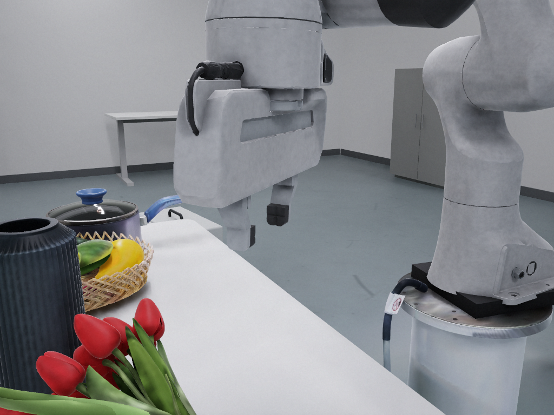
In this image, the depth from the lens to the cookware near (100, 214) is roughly 93.4cm.
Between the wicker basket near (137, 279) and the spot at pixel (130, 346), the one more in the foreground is the spot at pixel (130, 346).
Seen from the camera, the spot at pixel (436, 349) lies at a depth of 77.9cm.
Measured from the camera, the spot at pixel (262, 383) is 57.2cm away.
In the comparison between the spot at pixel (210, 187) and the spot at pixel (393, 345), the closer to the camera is the spot at pixel (210, 187).
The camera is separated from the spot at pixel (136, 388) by 45.4cm.
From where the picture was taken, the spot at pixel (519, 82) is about 63.3cm away.
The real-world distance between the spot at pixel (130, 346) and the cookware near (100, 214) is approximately 52.5cm.
